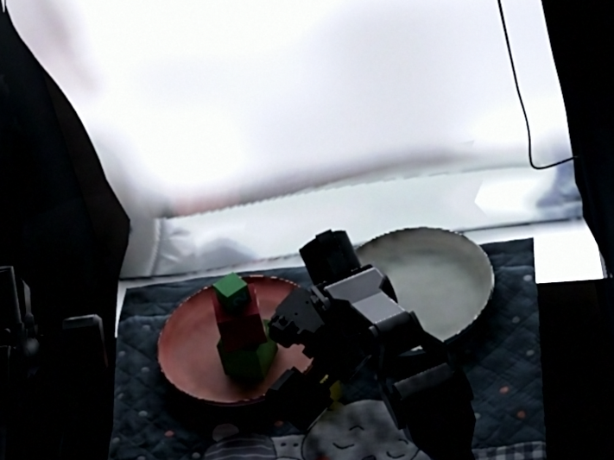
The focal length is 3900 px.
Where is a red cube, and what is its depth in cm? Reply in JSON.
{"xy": [239, 329], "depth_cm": 441.9}
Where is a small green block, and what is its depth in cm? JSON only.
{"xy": [239, 297], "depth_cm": 440.4}
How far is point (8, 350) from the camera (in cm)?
394.3
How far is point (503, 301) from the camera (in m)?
4.496
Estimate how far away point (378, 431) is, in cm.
439.2
